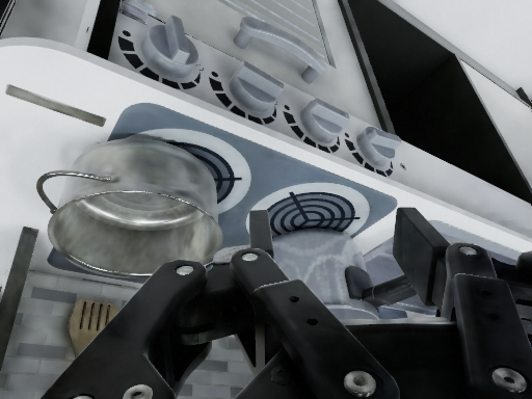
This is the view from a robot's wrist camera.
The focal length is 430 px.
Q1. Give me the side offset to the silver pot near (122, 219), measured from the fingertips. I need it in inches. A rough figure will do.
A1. 6 in to the left, roughly.

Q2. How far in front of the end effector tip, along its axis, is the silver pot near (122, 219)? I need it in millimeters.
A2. Approximately 189 mm.

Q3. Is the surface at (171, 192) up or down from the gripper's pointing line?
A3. The gripper should go down.

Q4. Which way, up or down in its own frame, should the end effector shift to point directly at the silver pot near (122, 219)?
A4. You'd move down.

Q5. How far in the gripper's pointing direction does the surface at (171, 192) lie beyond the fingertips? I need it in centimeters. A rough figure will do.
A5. That'd be 10 cm.

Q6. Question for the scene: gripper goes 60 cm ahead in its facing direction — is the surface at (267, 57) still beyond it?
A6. No

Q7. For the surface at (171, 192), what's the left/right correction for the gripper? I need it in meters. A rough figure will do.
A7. Best guess: 0.08 m to the left.

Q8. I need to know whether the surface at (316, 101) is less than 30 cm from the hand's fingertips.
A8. Yes

